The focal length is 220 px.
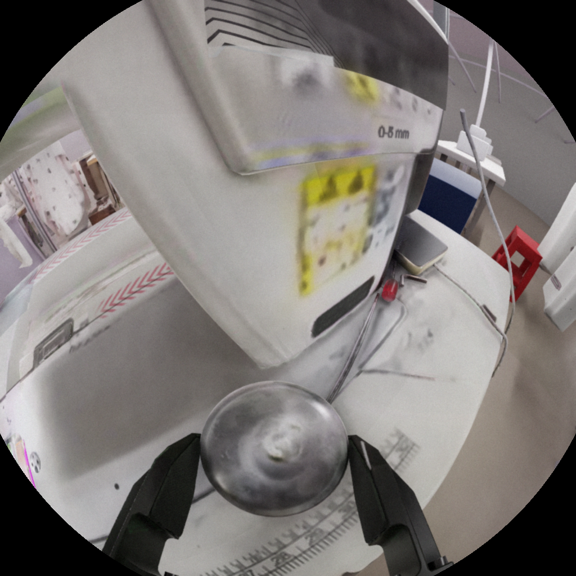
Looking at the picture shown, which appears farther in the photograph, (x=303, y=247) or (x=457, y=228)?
(x=457, y=228)

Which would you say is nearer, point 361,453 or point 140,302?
point 361,453

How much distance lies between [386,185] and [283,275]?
6.9 centimetres

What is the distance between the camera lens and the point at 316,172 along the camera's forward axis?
0.06 meters

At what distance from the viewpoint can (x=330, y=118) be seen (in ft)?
0.14

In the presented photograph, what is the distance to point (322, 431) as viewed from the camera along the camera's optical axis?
0.08 metres

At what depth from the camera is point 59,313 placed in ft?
0.52

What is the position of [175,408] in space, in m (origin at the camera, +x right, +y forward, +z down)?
(-0.073, 0.117, 0.078)

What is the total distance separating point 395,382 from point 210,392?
124 millimetres

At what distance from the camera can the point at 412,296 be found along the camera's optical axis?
7.04 inches

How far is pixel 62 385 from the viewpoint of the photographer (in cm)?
10.9

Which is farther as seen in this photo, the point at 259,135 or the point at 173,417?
the point at 173,417

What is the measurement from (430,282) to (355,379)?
131 mm

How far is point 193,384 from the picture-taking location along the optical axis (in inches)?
5.08

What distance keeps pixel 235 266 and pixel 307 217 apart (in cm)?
2.9

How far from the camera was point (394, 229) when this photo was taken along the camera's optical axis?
13.2 cm

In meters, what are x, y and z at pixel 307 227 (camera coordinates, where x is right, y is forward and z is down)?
(0.007, 0.076, -0.021)
